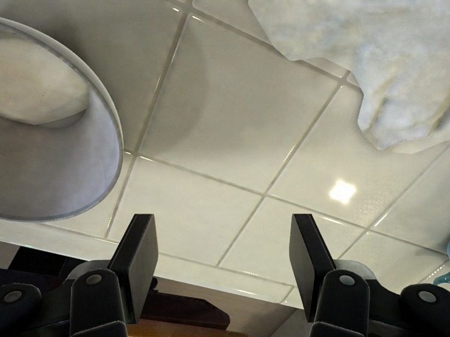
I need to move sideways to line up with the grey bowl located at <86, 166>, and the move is 9.4cm left.
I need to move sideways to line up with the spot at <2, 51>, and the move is 12.5cm left.
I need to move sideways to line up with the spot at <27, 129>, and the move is 13.8cm left.
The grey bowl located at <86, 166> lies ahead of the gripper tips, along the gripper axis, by 9.0cm.
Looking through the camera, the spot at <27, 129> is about 23.7cm away.
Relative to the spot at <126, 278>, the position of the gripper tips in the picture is higher.
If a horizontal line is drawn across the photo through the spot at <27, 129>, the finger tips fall below it.
